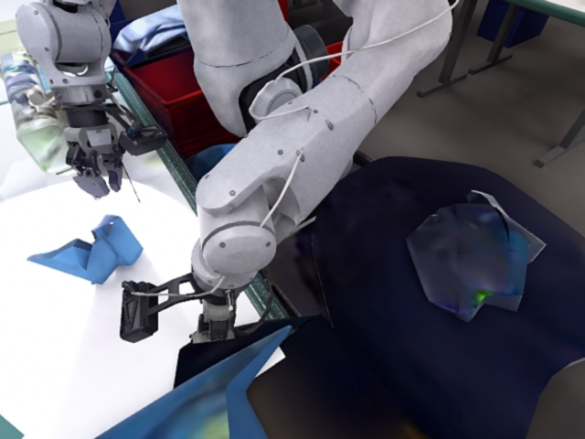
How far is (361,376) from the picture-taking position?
1.707 feet

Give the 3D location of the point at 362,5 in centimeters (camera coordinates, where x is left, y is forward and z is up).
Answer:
(-8.5, 42.1, 26.2)

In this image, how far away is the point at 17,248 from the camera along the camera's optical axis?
0.688 metres

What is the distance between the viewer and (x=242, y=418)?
0.445m

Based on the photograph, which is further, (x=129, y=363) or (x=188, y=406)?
(x=129, y=363)

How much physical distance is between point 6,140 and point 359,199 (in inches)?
37.38

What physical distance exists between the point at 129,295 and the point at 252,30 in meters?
0.548

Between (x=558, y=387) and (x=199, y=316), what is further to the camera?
(x=558, y=387)

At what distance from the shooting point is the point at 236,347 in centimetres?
53.9

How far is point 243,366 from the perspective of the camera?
0.491 meters

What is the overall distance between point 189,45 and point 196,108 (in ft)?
1.457

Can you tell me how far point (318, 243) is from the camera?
2.695 ft

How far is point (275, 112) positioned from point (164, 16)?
174.3 cm

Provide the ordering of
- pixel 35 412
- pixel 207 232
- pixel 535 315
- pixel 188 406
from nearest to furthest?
pixel 207 232
pixel 188 406
pixel 35 412
pixel 535 315

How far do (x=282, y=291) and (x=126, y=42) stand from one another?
1502mm

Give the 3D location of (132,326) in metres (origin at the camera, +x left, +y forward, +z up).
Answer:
(0.188, 0.405, -0.126)

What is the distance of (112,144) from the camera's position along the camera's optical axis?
58.9cm

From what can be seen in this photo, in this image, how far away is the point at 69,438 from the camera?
18.74 inches

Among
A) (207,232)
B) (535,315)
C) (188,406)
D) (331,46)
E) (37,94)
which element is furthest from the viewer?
(331,46)

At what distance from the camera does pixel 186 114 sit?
4.602 ft

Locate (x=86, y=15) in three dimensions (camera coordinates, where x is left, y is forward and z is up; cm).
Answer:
(30.3, 50.6, 30.0)

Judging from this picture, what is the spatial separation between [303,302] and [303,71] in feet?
1.849

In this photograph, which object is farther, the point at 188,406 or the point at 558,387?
the point at 558,387
